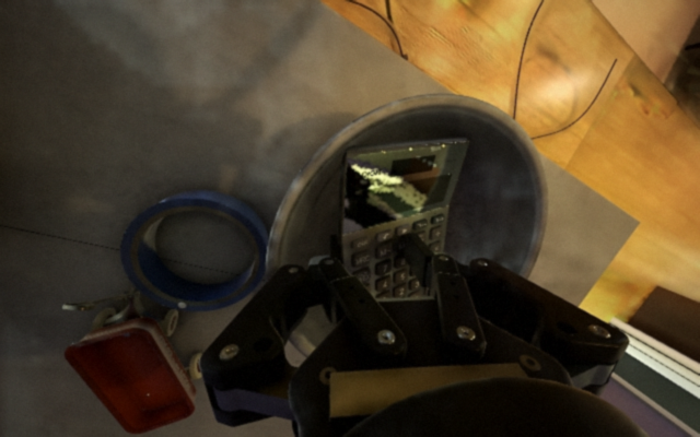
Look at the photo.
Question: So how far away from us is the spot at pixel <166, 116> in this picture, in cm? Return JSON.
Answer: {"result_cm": 15.8}

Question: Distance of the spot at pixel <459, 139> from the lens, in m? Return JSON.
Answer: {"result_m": 0.156}

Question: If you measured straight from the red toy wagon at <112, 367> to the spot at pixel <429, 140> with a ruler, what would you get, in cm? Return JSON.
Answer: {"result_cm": 28.7}

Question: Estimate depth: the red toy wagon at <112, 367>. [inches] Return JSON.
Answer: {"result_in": 7.0}

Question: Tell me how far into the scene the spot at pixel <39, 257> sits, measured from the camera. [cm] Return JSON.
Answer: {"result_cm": 16.6}

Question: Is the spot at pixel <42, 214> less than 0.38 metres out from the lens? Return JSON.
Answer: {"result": true}

